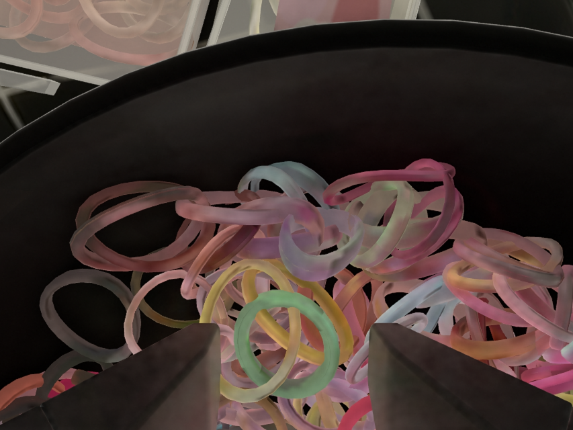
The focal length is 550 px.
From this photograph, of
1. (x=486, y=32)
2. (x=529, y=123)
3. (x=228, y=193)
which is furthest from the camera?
(x=228, y=193)

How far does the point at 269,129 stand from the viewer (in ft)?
0.30

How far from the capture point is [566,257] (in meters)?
0.11

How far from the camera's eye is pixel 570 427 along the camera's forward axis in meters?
0.04

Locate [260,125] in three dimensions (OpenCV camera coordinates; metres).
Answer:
(-0.004, -0.015, 0.090)

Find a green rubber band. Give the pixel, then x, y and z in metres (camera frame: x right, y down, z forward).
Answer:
(297, 302), at (0.002, 0.015, 0.096)

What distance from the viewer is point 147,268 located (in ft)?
0.31

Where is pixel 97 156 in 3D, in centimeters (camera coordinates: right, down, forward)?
(-2.8, -0.9, 8.1)

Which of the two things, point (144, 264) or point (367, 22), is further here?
point (144, 264)

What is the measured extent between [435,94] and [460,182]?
0.03 meters

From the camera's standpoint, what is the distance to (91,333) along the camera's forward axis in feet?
0.39

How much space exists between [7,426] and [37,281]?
2.41 inches

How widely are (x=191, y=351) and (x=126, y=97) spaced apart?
0.03 meters

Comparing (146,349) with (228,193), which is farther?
(228,193)

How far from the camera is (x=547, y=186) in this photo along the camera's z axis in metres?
0.10

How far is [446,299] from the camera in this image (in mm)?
107

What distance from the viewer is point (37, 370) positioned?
0.11 m

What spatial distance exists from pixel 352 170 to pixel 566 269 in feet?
0.14
